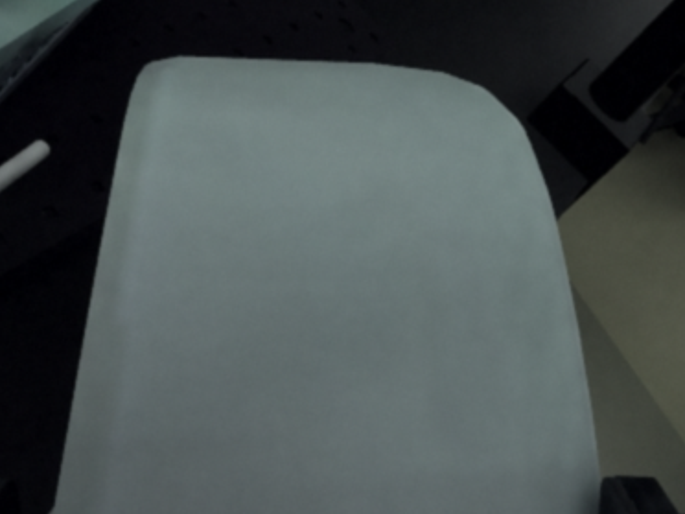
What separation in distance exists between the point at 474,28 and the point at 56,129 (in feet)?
1.158

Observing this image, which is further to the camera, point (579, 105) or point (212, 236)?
point (579, 105)

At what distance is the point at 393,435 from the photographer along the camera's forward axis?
140 millimetres

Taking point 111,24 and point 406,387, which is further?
point 111,24

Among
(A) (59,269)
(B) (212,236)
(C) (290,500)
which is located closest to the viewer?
(C) (290,500)

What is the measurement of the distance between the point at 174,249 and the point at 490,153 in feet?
0.177

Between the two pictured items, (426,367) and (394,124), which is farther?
(394,124)

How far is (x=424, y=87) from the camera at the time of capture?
0.588ft

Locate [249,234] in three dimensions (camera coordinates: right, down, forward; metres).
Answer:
(-0.014, -0.003, 0.159)

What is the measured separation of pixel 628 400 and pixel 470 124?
5.788 ft

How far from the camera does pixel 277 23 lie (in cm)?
53.1

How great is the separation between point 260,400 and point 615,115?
530mm

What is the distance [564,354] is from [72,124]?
11.91 inches

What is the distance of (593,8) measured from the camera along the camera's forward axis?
2.667 ft

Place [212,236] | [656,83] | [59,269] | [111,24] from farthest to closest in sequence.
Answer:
1. [656,83]
2. [111,24]
3. [59,269]
4. [212,236]

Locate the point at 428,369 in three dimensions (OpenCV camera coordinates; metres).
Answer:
(0.012, 0.016, 0.146)

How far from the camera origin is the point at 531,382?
0.146 metres

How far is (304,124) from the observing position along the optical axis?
0.172 meters

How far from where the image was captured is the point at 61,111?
0.413 metres

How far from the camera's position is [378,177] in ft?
0.542

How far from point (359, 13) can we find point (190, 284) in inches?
17.75

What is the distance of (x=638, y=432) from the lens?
180.1 centimetres

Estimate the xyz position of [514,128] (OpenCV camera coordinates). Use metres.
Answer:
(0.030, -0.022, 0.178)
